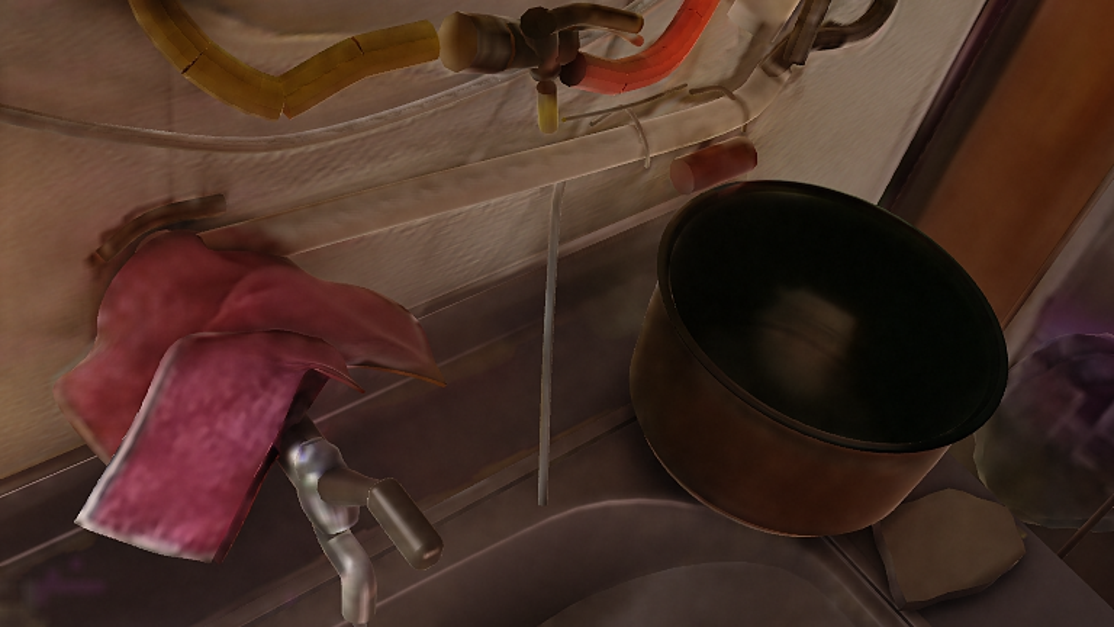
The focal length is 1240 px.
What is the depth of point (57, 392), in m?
0.58
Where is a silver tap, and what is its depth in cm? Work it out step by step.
Position in the image: (316, 459)
Opposite edges: (295, 423), (375, 610)
Size in pixels = sqrt((375 - 295)^2 + (610 - 423)^2) = 203 px
Real size ≈ 9.0 cm
Distance from the camera = focal length * real size / size in pixels = 1240 * 9.0 / 203 = 55.0 cm
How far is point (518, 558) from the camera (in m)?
0.81
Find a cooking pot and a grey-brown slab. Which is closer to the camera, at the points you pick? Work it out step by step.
Cooking pot: at (855, 382), depth ≈ 92.3 cm
Grey-brown slab: at (960, 556), depth ≈ 82.5 cm
Compare the depths: 82.5 < 92.3
Answer: grey-brown slab
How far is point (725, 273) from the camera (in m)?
0.91
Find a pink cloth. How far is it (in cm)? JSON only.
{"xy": [225, 340], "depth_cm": 53.4}
